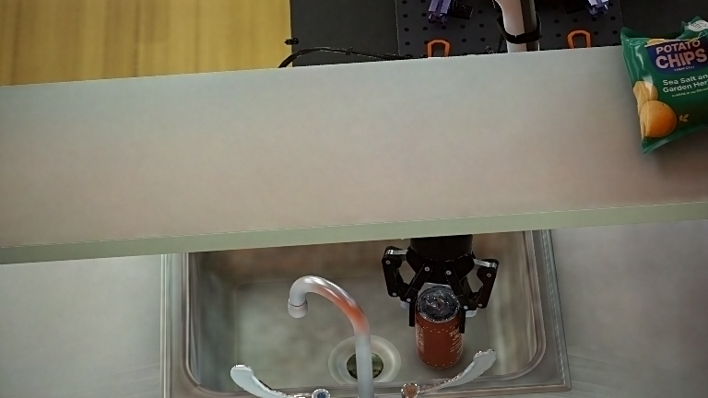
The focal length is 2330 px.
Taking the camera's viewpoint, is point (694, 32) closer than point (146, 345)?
Yes

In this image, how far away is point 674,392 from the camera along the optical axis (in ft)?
8.931

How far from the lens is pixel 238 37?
14.277 ft

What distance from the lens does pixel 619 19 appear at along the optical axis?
10.335ft

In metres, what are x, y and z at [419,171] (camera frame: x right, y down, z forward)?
(0.065, -0.027, 2.294)

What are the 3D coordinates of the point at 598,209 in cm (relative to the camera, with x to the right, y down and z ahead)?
(23.7, 1.0, 225.7)

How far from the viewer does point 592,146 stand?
2.303m

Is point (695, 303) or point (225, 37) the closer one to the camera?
point (695, 303)

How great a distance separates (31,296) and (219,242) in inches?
25.66

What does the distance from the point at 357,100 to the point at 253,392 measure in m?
0.465

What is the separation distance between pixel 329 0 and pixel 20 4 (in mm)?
1372

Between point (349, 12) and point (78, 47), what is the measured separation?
126.8cm

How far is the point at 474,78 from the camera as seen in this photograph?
7.753ft

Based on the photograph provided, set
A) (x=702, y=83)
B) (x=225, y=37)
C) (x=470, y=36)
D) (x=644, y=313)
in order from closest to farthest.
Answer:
(x=702, y=83), (x=644, y=313), (x=470, y=36), (x=225, y=37)

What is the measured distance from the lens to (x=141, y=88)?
2377 mm

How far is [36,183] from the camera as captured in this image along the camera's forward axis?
2309 mm

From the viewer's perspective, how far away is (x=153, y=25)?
4.383 meters

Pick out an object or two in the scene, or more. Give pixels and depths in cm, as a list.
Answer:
- faucet handle (477,368): 265.8 cm
- faucet spout (316,283): 254.4 cm
- green chip packet (671,65): 230.6 cm
- red can (444,325): 282.9 cm
